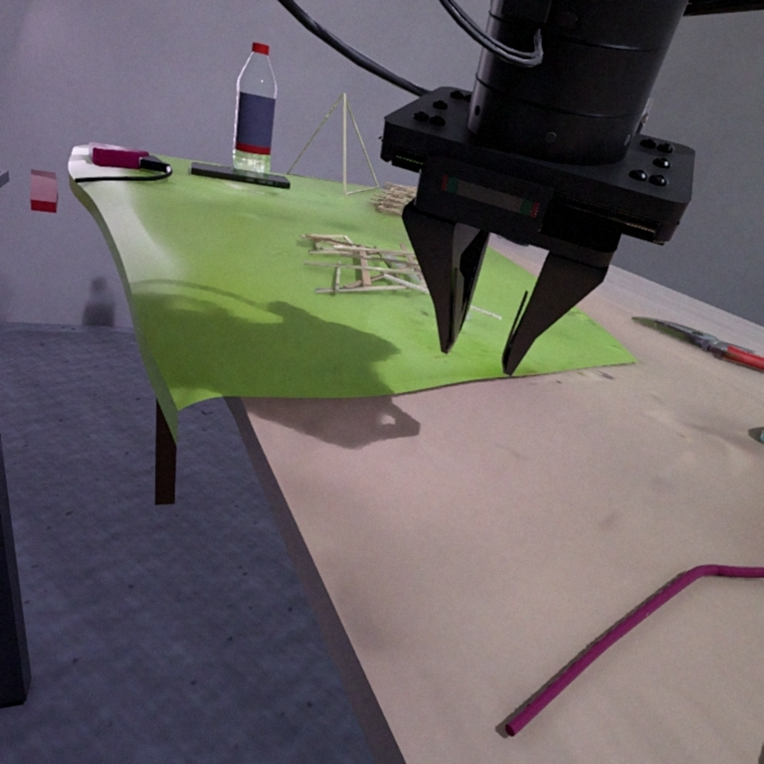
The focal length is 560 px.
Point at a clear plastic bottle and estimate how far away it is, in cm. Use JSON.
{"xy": [259, 121], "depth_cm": 99.4}
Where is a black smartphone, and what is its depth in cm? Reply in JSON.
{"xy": [261, 177], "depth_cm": 95.1}
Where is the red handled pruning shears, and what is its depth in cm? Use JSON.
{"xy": [745, 357], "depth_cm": 52.1}
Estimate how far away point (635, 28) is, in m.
0.153
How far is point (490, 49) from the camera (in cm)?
14.4
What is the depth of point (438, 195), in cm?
19.2
